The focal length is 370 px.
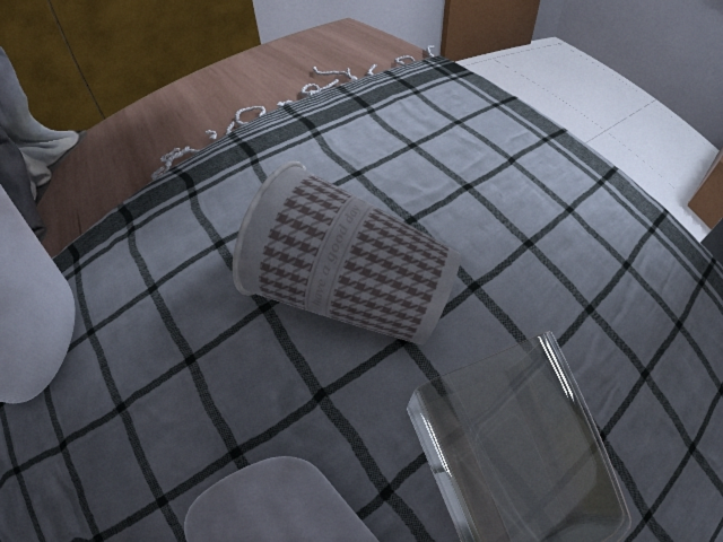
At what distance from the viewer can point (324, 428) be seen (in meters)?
0.17

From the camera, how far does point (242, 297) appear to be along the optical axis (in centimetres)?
21.6

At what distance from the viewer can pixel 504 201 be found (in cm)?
25.0

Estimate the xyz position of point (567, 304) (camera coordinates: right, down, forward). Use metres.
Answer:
(0.127, 0.021, 0.206)

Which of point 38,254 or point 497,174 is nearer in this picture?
point 38,254

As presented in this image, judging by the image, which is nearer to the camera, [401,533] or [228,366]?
[401,533]

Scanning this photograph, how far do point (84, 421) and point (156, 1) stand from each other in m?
0.75

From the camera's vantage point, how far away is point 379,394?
0.601 feet

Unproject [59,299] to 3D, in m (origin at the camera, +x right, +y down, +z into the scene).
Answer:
(-0.197, 0.019, 0.187)

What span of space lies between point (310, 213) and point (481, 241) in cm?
12.4

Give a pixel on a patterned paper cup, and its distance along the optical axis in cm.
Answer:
(292, 243), 15.8 cm

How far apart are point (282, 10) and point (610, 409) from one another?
4.997ft

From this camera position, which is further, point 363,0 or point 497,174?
point 363,0

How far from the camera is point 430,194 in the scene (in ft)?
0.83

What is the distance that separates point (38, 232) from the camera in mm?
257

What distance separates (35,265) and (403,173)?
259 mm

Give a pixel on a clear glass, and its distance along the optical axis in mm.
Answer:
(512,412), 121 mm

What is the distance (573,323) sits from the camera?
199 mm

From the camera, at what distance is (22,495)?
0.455ft
